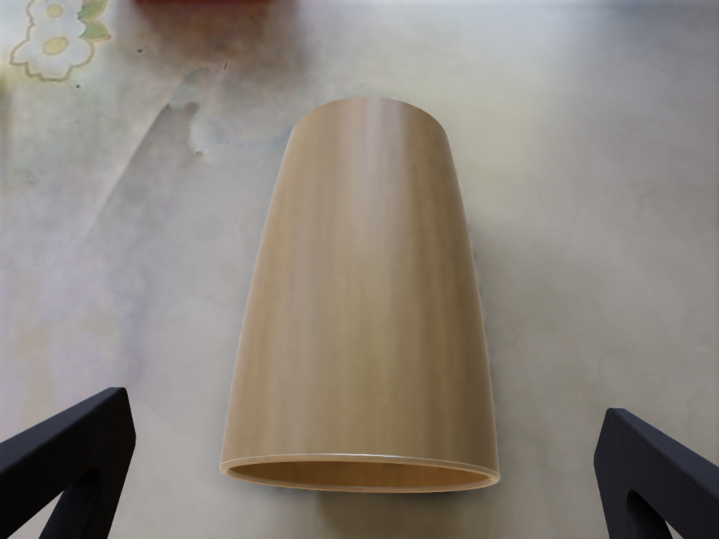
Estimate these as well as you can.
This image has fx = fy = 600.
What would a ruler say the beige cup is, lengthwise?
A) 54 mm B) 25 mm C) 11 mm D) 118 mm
D) 118 mm
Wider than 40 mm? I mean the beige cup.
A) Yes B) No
A) Yes
